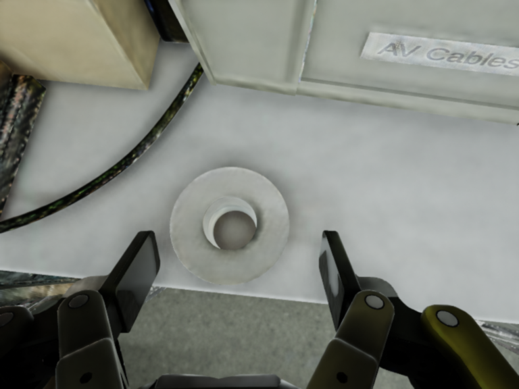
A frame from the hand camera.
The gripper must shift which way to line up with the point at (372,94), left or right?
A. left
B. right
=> B
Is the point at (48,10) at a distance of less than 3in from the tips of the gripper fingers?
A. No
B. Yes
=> A
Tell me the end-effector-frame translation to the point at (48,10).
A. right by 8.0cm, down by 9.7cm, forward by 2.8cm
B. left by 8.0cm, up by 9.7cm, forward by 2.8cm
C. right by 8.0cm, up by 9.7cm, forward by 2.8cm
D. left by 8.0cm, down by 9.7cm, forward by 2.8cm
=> B
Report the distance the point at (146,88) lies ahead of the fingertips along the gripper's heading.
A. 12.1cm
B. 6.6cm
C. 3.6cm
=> B
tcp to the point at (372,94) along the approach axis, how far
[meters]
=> 0.017m
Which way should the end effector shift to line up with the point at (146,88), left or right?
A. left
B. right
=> A
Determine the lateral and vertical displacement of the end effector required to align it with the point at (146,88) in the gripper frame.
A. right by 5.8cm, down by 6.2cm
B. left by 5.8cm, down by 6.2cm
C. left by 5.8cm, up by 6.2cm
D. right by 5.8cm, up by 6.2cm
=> C
